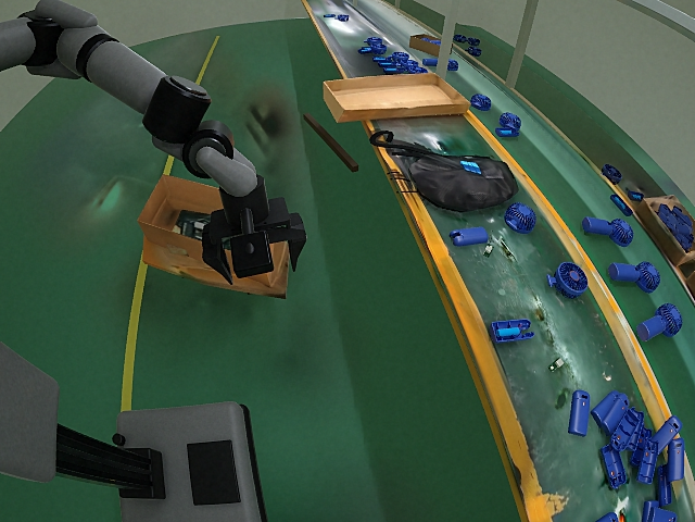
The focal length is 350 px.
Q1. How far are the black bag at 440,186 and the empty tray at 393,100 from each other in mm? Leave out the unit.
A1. 561

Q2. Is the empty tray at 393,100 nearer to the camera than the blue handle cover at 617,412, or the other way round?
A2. blue handle cover

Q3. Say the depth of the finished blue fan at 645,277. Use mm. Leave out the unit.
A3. 666

